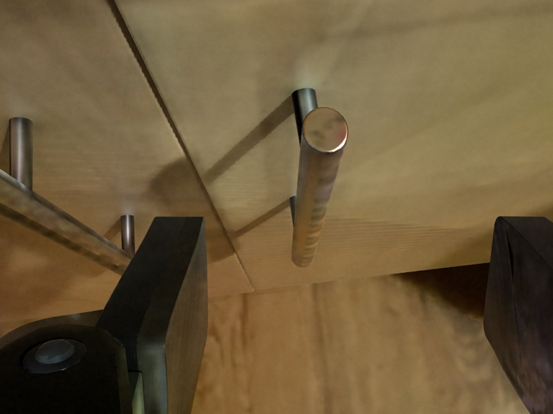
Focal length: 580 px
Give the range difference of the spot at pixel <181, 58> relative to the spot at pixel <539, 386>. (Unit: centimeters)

Roughly 8.0 cm.

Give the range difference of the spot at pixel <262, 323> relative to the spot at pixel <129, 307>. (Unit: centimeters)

Roughly 74.8 cm.

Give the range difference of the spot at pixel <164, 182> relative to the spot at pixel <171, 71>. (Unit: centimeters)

Roughly 9.8 cm.

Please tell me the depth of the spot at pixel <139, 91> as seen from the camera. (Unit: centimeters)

Roughly 17.3 cm.

